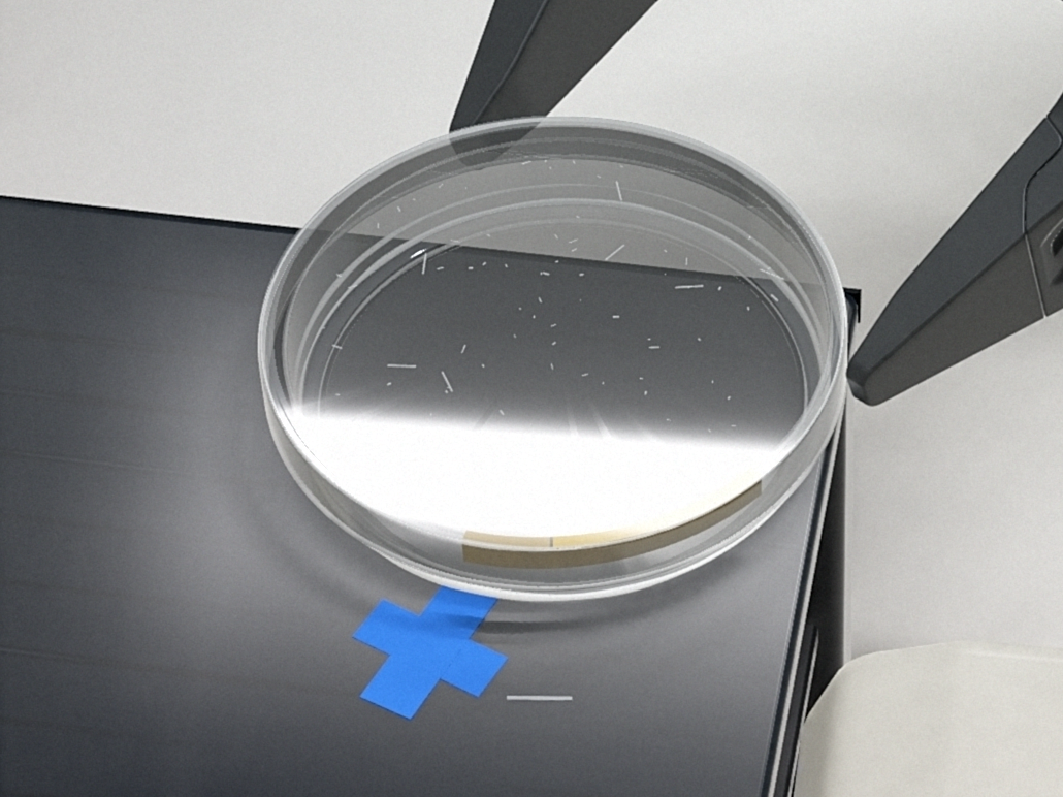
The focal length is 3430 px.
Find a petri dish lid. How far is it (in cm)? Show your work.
Position in the image: (524, 333)
Opposite edges: (258, 353), (847, 353)
Size in pixels = 847 − 258 = 589 px
Real size ≈ 9.2 cm
Depth = focal length × real size / size in pixels = 3430 × 9.2 / 589 = 53.6 cm
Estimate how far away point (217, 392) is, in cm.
55.9
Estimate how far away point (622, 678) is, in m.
0.519
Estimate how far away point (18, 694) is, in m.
0.520
